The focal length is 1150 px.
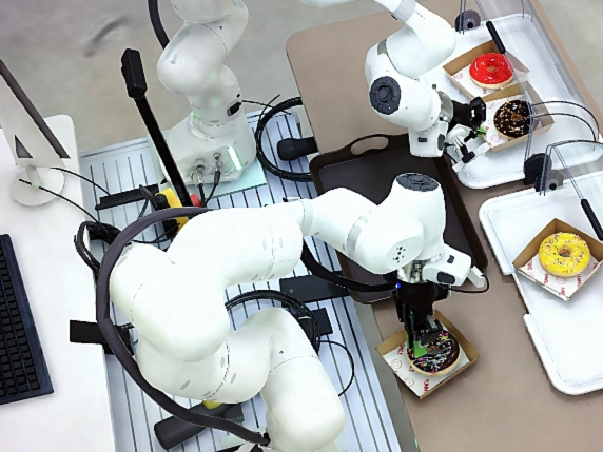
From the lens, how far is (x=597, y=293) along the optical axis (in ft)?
7.07

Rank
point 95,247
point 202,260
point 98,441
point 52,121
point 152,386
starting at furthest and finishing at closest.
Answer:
point 52,121 > point 95,247 > point 98,441 > point 152,386 > point 202,260

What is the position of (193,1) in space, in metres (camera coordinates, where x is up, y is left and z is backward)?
(0.428, 0.206, -2.200)

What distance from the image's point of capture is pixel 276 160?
2623 mm

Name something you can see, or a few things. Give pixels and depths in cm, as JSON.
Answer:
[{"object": "keyboard", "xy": [4, 330], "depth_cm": 233.0}, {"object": "monitor", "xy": [24, 124], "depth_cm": 234.0}, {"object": "brown cardboard box", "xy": [461, 339], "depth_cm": 211.4}]

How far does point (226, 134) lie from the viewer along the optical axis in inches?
98.78

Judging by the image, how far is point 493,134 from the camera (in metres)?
2.39

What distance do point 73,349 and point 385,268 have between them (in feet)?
2.58

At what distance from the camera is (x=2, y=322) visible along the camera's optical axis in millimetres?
2344

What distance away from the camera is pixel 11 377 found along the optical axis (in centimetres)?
226.0

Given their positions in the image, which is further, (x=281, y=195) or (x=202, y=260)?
(x=281, y=195)

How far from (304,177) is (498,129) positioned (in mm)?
448

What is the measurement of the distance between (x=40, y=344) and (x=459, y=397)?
2.775ft

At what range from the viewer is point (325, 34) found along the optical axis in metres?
2.67

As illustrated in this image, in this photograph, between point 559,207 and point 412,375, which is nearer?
point 412,375

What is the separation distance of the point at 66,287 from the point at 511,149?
96.8 cm

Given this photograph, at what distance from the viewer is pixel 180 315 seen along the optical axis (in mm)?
1530

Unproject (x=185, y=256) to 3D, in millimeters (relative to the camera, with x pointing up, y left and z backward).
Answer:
(-42, 162, -1605)
